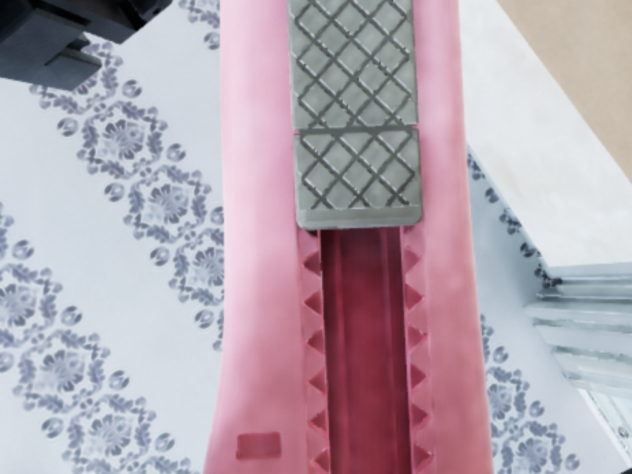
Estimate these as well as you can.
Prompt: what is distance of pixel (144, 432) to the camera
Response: approximately 585 mm

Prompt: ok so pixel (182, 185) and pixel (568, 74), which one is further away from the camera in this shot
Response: pixel (182, 185)

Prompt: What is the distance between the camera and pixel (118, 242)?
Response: approximately 589 mm

